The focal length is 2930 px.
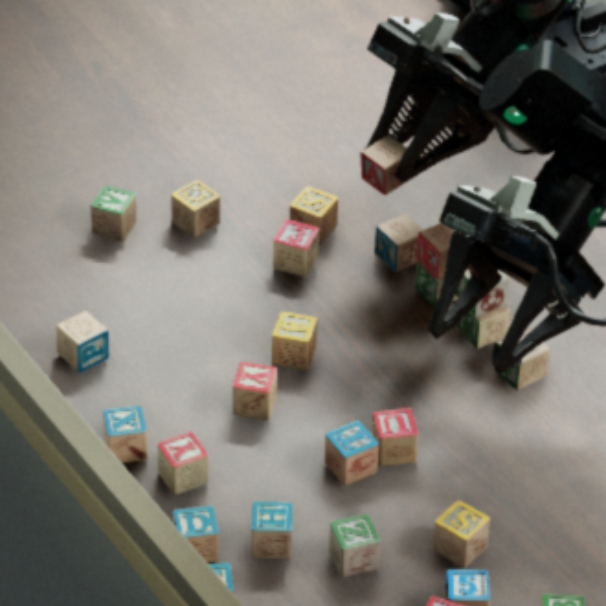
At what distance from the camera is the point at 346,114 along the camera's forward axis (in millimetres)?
2548

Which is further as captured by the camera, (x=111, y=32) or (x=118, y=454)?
(x=111, y=32)

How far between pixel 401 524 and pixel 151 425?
21.5 cm

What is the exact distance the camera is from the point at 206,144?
2.513m

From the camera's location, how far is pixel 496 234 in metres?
2.145

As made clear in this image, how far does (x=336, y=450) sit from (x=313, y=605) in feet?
0.444

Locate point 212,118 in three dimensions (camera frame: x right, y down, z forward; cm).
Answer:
(-7.9, -16.0, 254.0)

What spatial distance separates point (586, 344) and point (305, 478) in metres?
0.272

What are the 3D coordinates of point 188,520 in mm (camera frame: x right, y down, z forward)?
(-84, 159, 2135)

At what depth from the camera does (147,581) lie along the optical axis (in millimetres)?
1640

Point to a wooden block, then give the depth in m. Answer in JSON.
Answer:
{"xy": [190, 202], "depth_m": 2.408}

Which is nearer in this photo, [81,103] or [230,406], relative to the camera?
[230,406]

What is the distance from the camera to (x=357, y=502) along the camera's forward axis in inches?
86.39

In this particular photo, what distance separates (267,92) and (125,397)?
0.405 meters

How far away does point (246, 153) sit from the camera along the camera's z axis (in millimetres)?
2505

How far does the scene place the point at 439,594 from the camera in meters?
2.126

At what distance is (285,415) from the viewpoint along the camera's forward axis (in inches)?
89.09

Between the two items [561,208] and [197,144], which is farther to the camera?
[197,144]
